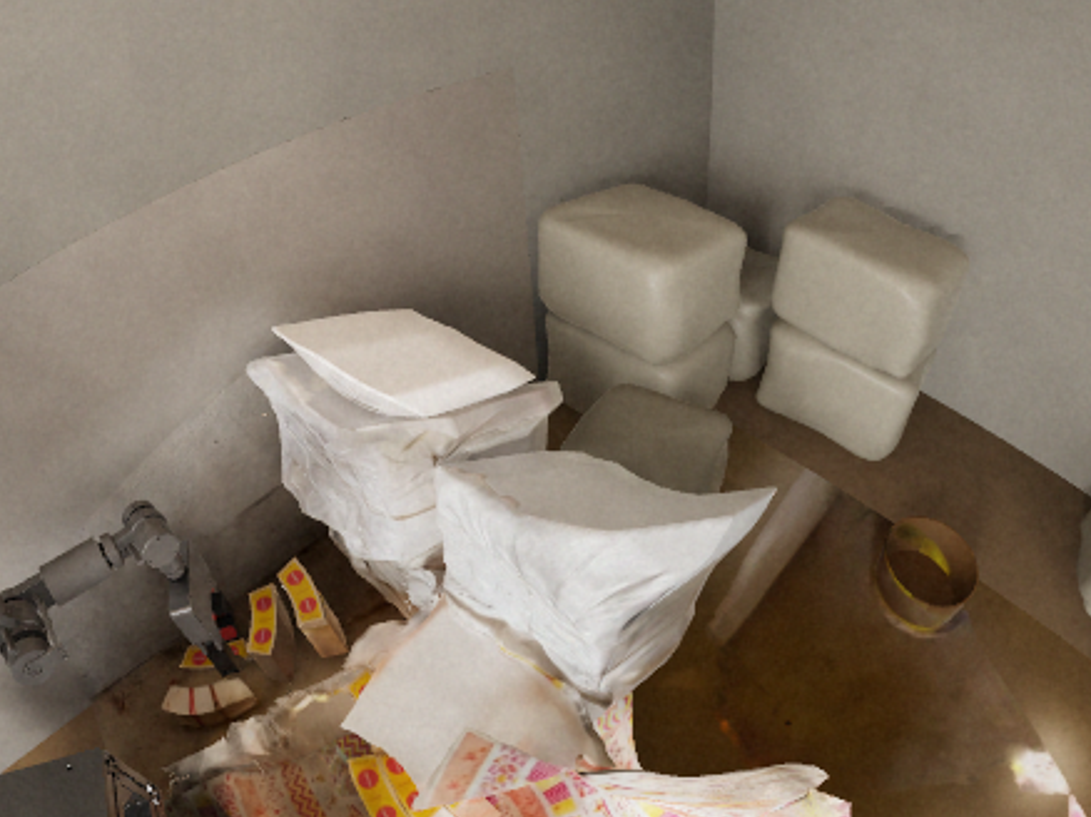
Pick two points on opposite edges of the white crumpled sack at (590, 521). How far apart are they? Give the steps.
True span ≈ 40.9 cm
Edge pixels: (498, 458), (698, 595)
Span in pixels = √((698 − 498)² + (595 − 458)²) = 242 px
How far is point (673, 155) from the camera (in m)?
1.760
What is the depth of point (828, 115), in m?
1.506
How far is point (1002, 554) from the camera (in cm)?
135.8
